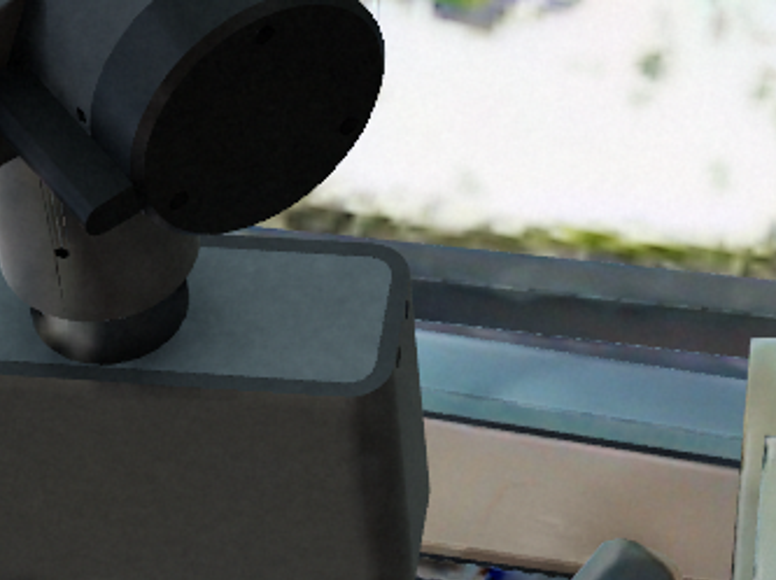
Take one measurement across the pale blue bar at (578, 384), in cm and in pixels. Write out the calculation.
Actual size ≈ 2.7 cm
Opposite edges: (571, 432), (583, 356)
Apparent size = √((583 − 571)² + (432 − 356)²) = 77 px
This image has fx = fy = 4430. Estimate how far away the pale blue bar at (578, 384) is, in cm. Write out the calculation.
Depth = focal length × actual size ÷ apparent size = 4430 × 2.7 ÷ 77 = 155.3 cm
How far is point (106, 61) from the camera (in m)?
0.860
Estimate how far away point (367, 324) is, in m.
1.022
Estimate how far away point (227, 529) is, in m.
1.058
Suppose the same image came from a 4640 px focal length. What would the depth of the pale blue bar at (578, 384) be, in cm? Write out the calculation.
Depth = focal length × actual size ÷ apparent size = 4640 × 2.7 ÷ 77 = 162.7 cm
